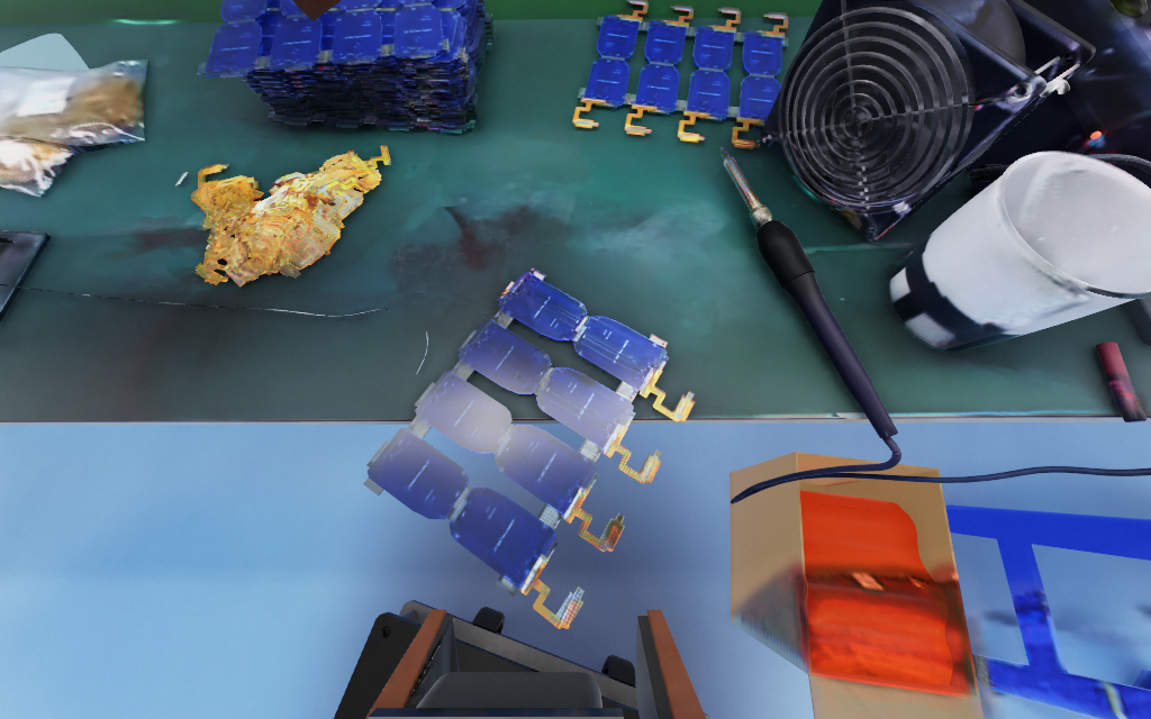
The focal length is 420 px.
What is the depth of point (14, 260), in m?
0.30
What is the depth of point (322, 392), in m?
0.26
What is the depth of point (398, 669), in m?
0.10
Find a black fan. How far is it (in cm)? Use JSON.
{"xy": [968, 67], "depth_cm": 20.9}
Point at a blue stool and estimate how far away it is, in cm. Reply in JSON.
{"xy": [1135, 540], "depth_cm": 62.5}
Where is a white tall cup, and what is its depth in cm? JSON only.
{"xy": [1088, 234], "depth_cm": 23.5}
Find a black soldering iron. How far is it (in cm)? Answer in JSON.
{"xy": [777, 243], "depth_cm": 27.3}
